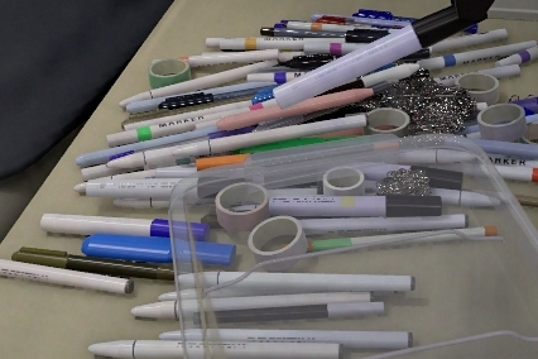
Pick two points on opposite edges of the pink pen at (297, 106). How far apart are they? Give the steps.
Real size ~ 14.6 cm
Opposite edges: (217, 125), (372, 90)
Apparent size = sqrt((372 - 217)**2 + (125 - 90)**2) = 159 px
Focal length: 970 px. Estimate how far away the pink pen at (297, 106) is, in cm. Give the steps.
Distance from the camera = focal length * real size / apparent size = 970 * 14.6 / 159 = 89.1 cm
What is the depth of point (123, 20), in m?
1.575
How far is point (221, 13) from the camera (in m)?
1.169
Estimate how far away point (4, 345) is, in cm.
67.6
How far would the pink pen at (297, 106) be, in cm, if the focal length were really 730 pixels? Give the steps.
Distance from the camera = focal length * real size / apparent size = 730 * 14.6 / 159 = 67.0 cm
